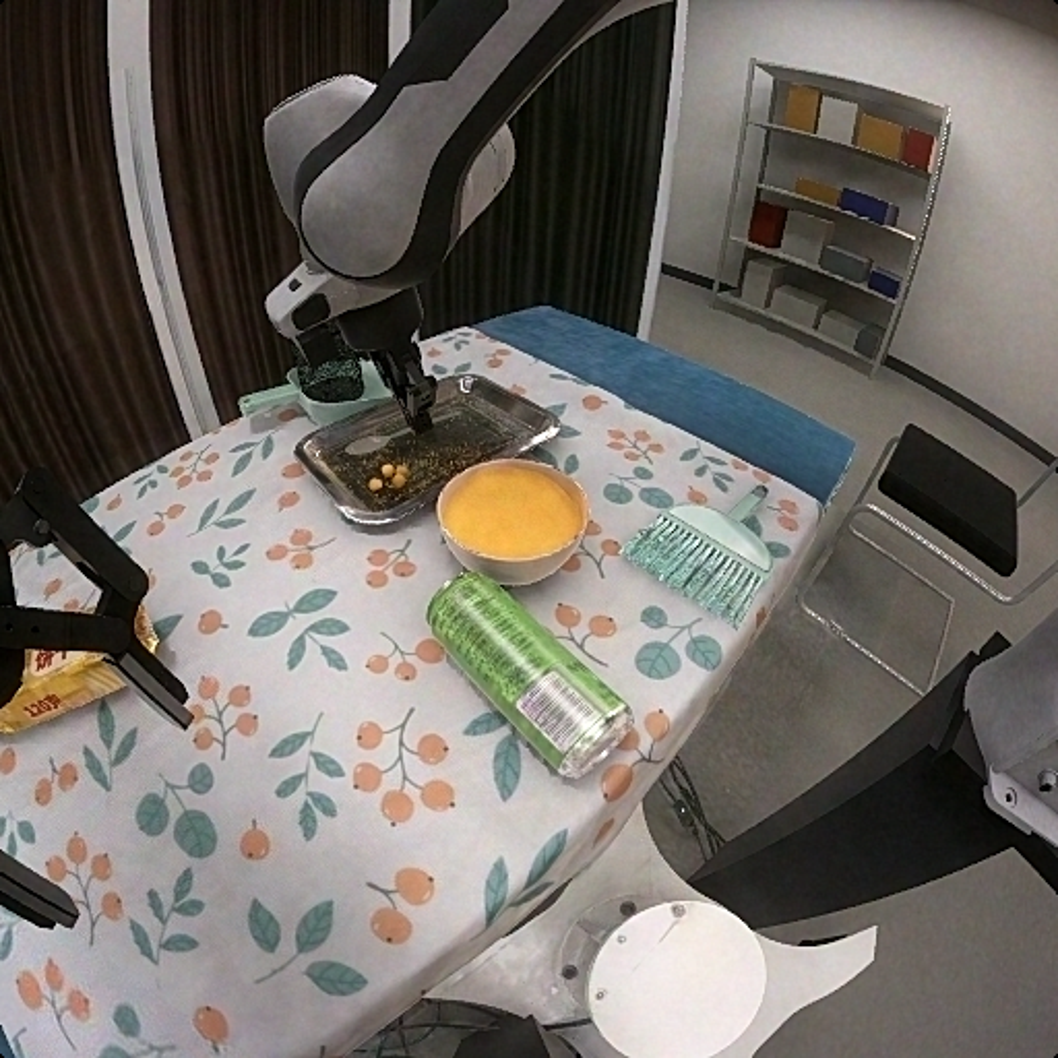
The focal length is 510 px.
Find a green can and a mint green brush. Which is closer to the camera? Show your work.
Green can: pixel (552, 718), depth ~ 26.9 cm
Mint green brush: pixel (740, 540), depth ~ 44.0 cm
Depths: 26.9 < 44.0
Answer: green can
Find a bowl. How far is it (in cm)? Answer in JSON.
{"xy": [515, 509], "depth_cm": 41.2}
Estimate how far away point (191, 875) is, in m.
0.216
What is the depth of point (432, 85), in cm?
16.3
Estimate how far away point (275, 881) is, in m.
0.225
